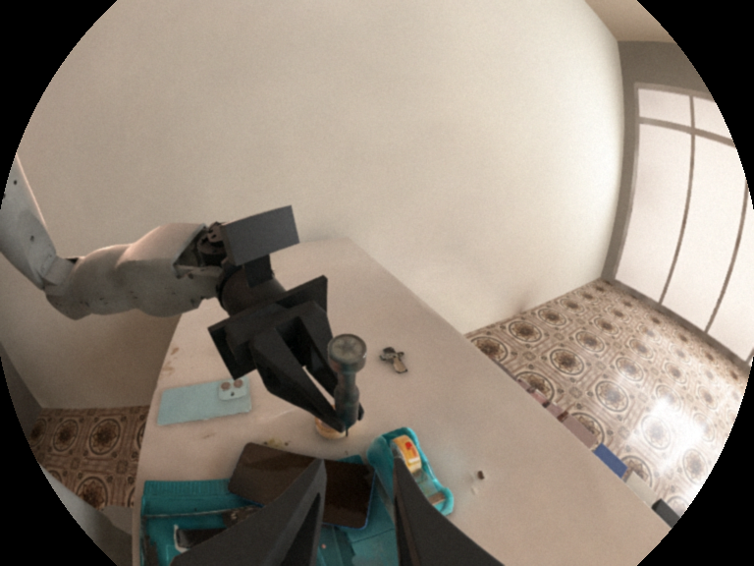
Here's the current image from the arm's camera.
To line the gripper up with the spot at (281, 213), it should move 2 in to the left and 4 in up.
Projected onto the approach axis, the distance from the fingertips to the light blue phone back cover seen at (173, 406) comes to 7 in.
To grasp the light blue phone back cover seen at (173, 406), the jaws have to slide left.
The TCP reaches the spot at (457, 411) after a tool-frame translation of 5 in to the right, 6 in down and 9 in forward.
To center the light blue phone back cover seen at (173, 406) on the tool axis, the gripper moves 12 in to the left and 6 in down.
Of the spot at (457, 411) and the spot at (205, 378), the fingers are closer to the spot at (457, 411).
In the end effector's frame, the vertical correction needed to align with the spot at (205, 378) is 5 in down.
